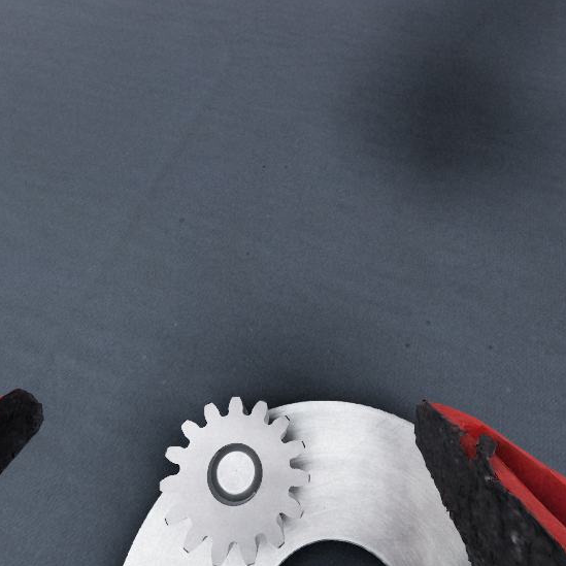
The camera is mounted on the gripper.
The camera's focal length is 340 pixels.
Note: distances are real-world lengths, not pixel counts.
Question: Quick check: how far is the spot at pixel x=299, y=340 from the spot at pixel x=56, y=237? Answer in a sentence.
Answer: The Euclidean distance from the spot at pixel x=299, y=340 to the spot at pixel x=56, y=237 measures 13.5 cm.

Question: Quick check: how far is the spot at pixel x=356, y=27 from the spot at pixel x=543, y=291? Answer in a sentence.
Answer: The Euclidean distance from the spot at pixel x=356, y=27 to the spot at pixel x=543, y=291 measures 24.3 cm.

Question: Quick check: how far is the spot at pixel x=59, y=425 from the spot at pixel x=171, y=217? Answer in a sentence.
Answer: The Euclidean distance from the spot at pixel x=59, y=425 to the spot at pixel x=171, y=217 measures 10.7 cm.

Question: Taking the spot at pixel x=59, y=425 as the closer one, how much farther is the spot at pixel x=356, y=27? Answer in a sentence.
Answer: Seen from the camera, the spot at pixel x=356, y=27 lies further off than the spot at pixel x=59, y=425 by about 14.2 cm.

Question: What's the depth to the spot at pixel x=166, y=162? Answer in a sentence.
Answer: The spot at pixel x=166, y=162 appears at a camera distance of 19.9 cm.

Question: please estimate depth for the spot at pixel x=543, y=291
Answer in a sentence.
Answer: The image puts the spot at pixel x=543, y=291 at a depth of 16.2 cm.

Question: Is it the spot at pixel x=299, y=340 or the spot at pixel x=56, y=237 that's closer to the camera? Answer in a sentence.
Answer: Of the spot at pixel x=299, y=340 and the spot at pixel x=56, y=237, nearest the camera position is the spot at pixel x=299, y=340.

